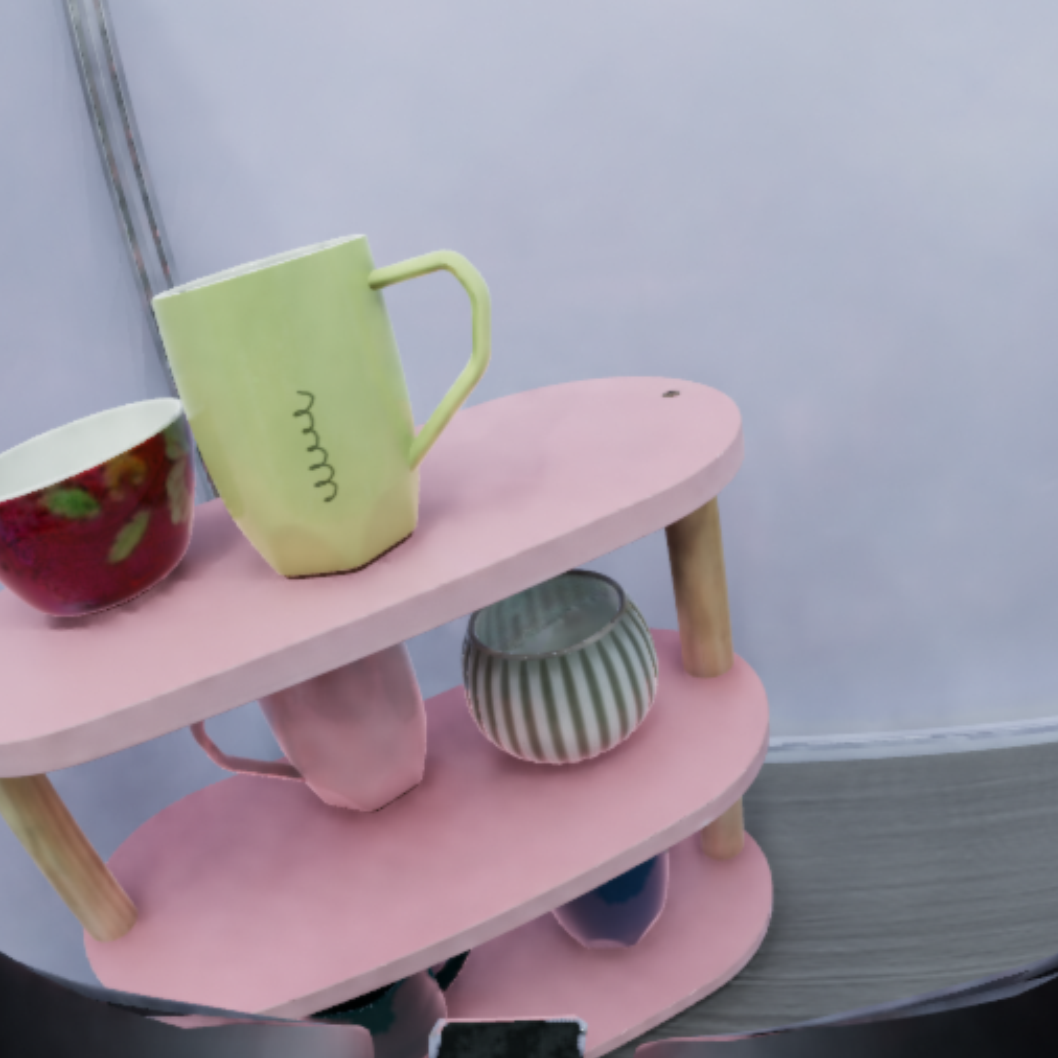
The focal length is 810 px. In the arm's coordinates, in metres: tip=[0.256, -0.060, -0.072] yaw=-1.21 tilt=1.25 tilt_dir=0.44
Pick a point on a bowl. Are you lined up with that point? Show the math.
Bowl: pixel (26, 509)
Going straight down, the gripper lands at: (506, 1053)
Offset right in the picture ≈ -0.163 m
Offset up in the picture ≈ 0.199 m
Picture right, in the arm's axes = (cos(yaw), sin(yaw)) = (cos(-1.21), sin(-1.21)) = (0.353, -0.936)
Picture up, in the arm's axes = (-sin(yaw), cos(yaw)) = (0.936, 0.353)
Move = offset right · picture right + offset up · picture up = -0.163 · (0.353, -0.936) + 0.199 · (0.936, 0.353) = (0.129, 0.223) m
Goal = tip + move = (0.256, -0.060) + (0.129, 0.223) = (0.385, 0.163) m
Length of the move = √(0.129² + 0.223²) = 0.258 m
Lined up (within 0.02 m)? 0.258 ≥ 0.02, so no
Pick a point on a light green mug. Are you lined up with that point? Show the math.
Light green mug: pixel (243, 360)
Going straight down, the gripper lands at: (506, 1053)
Offset right in the picture ≈ -0.066 m
Offset up in the picture ≈ 0.204 m
Picture right, in the arm's axes = (cos(yaw), sin(yaw)) = (cos(-1.21), sin(-1.21)) = (0.353, -0.936)
Picture up, in the arm's axes = (-sin(yaw), cos(yaw)) = (0.936, 0.353)
Move = offset right · picture right + offset up · picture up = -0.066 · (0.353, -0.936) + 0.204 · (0.936, 0.353) = (0.168, 0.134) m
Goal = tip + move = (0.256, -0.060) + (0.168, 0.134) = (0.424, 0.074) m
Length of the move = √(0.168² + 0.134²) = 0.215 m
Lined up (within 0.02 m)? 0.215 ≥ 0.02, so no
